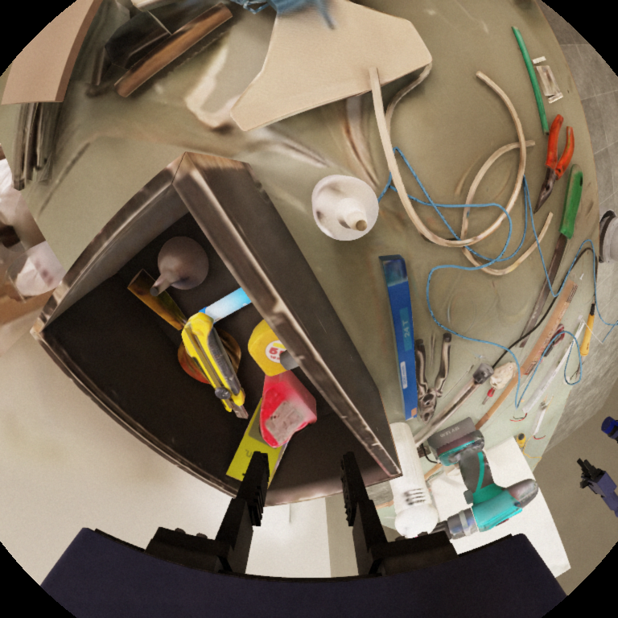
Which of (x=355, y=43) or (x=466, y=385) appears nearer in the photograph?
(x=355, y=43)

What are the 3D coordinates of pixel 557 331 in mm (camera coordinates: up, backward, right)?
(-46, -370, 500)

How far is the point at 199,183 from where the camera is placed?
0.113m

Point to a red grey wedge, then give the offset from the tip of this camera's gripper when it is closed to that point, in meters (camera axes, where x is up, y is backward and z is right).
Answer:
(279, 411), offset (-0.054, -0.208, -0.036)

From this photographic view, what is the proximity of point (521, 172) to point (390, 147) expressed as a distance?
0.643 feet

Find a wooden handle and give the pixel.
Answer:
[187, 34]

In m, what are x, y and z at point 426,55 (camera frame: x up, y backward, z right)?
(0.228, -0.145, 0.105)

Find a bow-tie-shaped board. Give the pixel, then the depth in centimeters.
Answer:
[318,47], 14.6 centimeters

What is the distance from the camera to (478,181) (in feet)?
0.782

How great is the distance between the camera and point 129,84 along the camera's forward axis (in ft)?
0.527

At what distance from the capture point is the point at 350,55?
150mm

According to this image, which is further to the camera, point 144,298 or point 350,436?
point 350,436

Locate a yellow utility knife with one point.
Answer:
[223, 372]

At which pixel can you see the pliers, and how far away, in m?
[426,413], 0.436 m

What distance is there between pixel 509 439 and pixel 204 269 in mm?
887

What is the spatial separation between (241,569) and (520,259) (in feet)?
1.390

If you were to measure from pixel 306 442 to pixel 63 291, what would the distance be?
382 millimetres

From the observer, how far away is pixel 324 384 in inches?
7.18

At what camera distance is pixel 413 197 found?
249 millimetres

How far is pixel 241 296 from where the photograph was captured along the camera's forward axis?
282 millimetres

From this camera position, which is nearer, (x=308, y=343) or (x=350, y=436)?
(x=308, y=343)

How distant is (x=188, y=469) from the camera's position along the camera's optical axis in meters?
0.259

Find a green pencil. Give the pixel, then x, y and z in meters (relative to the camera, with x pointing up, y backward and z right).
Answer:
[544, 121], at (0.247, -0.188, 0.311)
